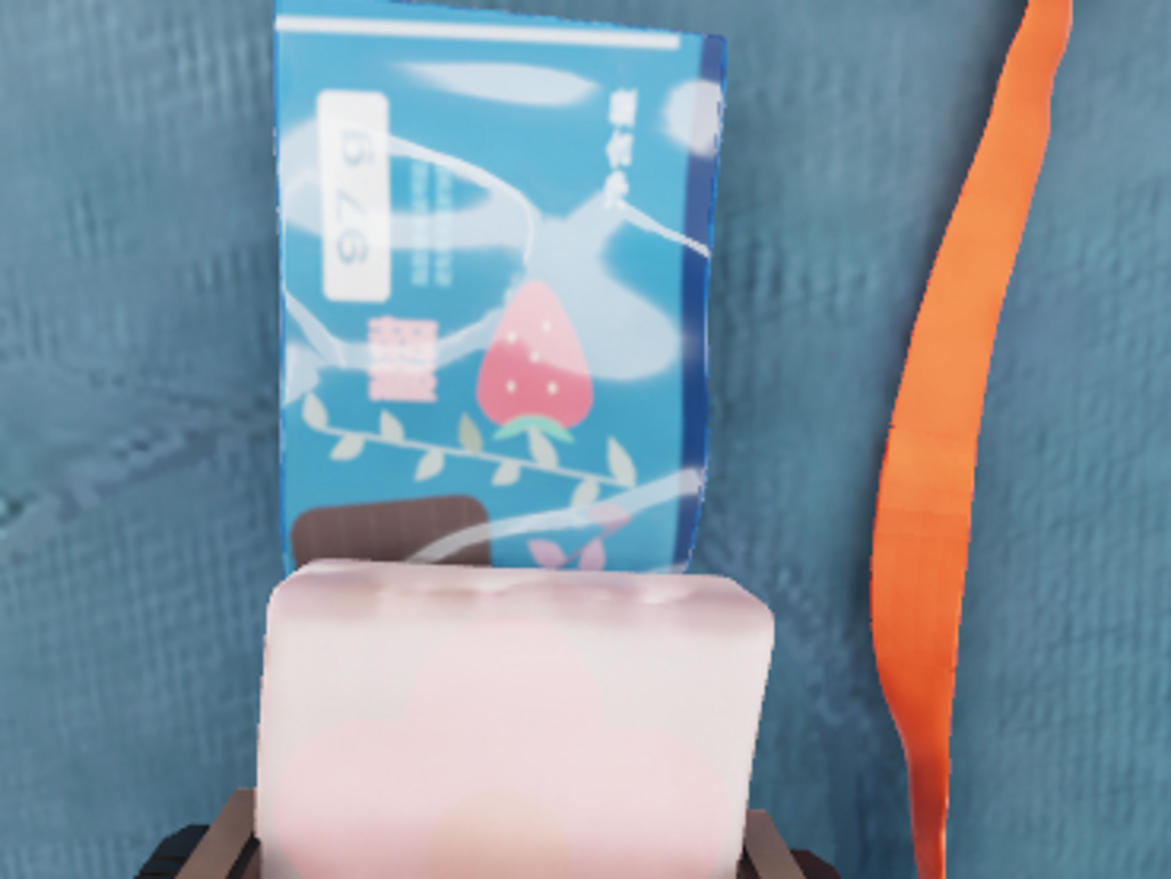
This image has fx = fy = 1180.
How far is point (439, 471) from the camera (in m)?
0.153
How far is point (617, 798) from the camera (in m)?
0.131
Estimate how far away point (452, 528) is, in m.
0.156
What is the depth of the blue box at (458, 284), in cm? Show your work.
Actual size ≈ 5.3 cm
Endpoints: (280, 284), (706, 284)
Size in the image = 706 - 280 = 426 px
Distance from the camera = focal length · actual size / size in the image = 1180 · 5.3 / 426 = 14.7 cm
